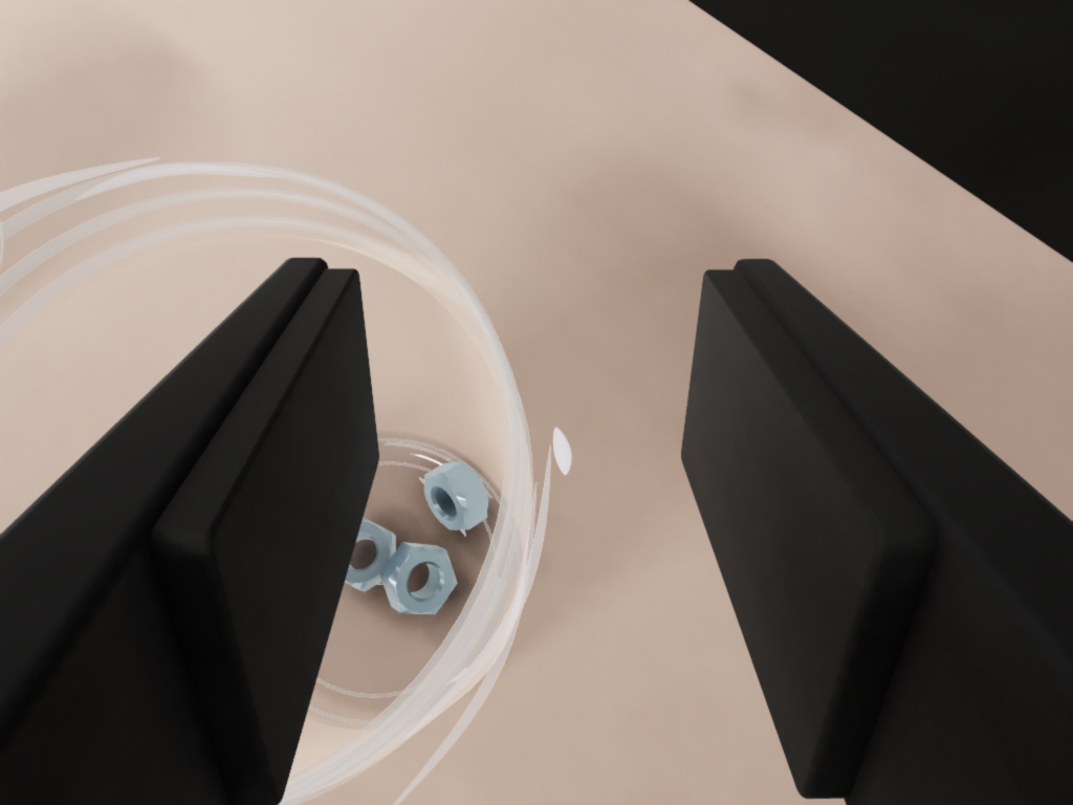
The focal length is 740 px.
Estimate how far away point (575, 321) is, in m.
0.245
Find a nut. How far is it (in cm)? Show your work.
Pixel: (445, 496)
Edge pixels: (439, 465), (474, 526)
Size in pixels = √((474 − 439)² + (526 − 465)²) = 70 px
Actual size ≈ 2.0 cm
Distance from the camera = focal length × actual size ÷ size in pixels = 740 × 2.0 ÷ 70 = 21.1 cm
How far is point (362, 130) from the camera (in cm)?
26.7
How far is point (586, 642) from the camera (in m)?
0.213
